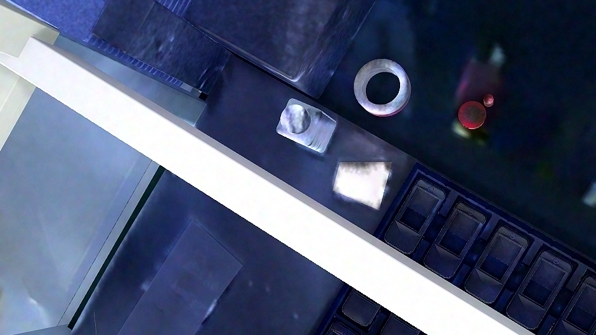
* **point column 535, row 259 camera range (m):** 1.041
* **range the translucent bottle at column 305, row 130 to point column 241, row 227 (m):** 0.210
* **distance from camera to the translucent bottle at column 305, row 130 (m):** 1.041
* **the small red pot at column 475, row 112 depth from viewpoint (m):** 1.080
